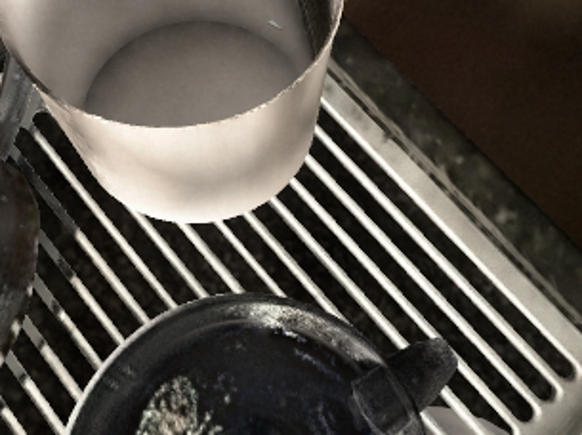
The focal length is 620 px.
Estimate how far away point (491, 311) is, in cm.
37.3
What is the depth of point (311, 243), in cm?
38.1
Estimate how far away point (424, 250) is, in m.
0.385
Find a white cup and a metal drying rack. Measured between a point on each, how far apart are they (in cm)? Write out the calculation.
White cup: pixel (161, 6), depth: about 38.6 cm
Metal drying rack: pixel (575, 405), depth: about 35.7 cm
Offset across the image: about 33.9 cm
Depth offset = 38.6 - 35.7 = 2.9 cm
Distance = sqrt(offset across the image^2 + depth offset^2) = sqrt(33.9^2 + 2.9^2) = 34.0 cm
